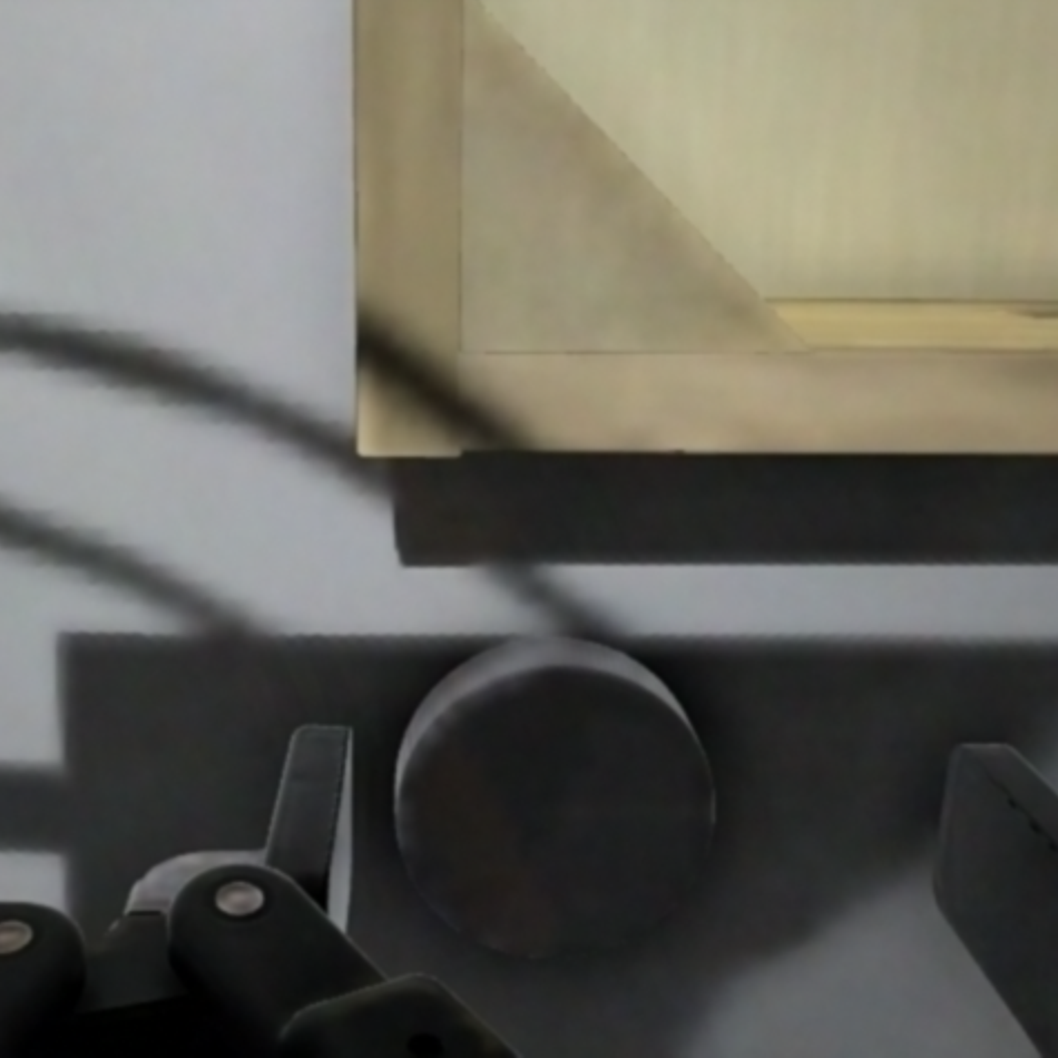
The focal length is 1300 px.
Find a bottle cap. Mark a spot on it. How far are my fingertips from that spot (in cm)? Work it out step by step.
Where the fingertips would meet: pixel (637, 776), depth ~ 16.9 cm
Bottle cap: pixel (542, 800), depth ~ 16.3 cm
Ahead = object depth - fingertip depth = 16.3 - 16.9 = -0.6 cm
Right of the fingertips ~ -1.3 cm
Down from the fingertips ~ 0.2 cm
Distance = sqrt(ahead**2 + right**2 + down**2) = sqrt((-0.6)**2 + (-1.3)**2 + 0.2**2) = 1.4 cm
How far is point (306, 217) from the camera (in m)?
0.156
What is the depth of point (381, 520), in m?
0.165
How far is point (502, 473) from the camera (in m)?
0.164
